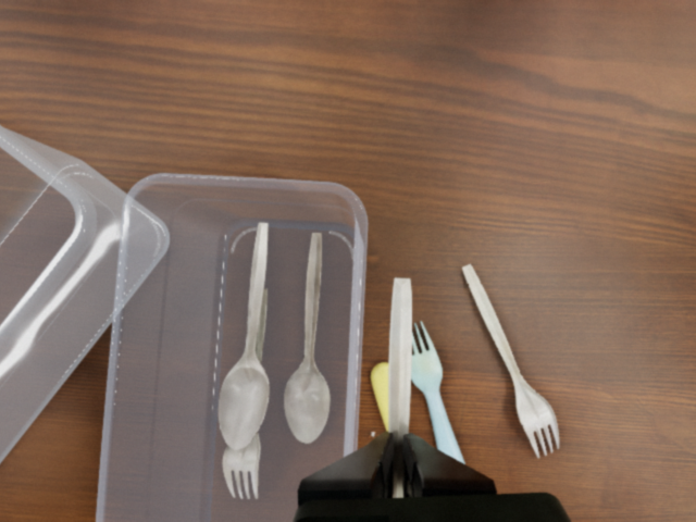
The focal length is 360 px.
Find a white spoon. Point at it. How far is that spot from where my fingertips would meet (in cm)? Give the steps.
Where the fingertips would meet: pixel (398, 443), depth ≈ 17.4 cm
White spoon: pixel (303, 414), depth ≈ 27.5 cm
Ahead = object depth - fingertip depth = 27.5 - 17.4 = 10.1 cm
Right of the fingertips ≈ -7.3 cm
Down from the fingertips ≈ 2.9 cm
Total distance = √(ahead² + right² + down²) = √(10.1² + (-7.3)² + 2.9²) = 12.8 cm
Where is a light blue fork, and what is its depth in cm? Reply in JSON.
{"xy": [423, 375], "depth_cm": 28.2}
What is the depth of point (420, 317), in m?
0.296
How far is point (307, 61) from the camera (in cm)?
30.0
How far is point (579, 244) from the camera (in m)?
0.301
